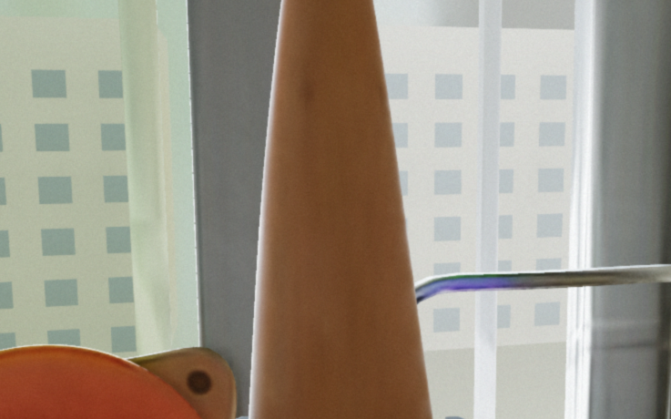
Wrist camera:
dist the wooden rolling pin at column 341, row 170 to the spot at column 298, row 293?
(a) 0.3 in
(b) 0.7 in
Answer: (b)
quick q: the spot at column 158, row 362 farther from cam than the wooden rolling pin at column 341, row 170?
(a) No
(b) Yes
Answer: (b)
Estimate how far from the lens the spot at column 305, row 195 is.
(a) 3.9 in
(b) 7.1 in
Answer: (a)
